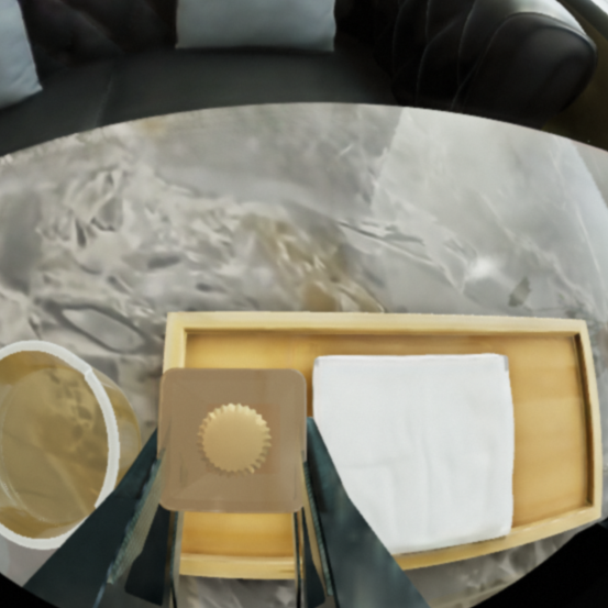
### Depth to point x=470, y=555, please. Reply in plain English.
It's roughly 15.6cm from the lens.

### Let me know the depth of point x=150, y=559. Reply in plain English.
It's about 8.5cm away.

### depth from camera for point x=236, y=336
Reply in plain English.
Roughly 19.8cm.

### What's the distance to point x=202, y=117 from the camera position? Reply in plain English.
Point x=202, y=117 sits about 27.4cm away.

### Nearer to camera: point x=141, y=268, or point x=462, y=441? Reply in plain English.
Point x=462, y=441 is closer to the camera.

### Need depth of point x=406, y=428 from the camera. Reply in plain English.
17.2cm, roughly.

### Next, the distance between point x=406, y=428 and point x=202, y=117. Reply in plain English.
Roughly 27.3cm in a straight line.

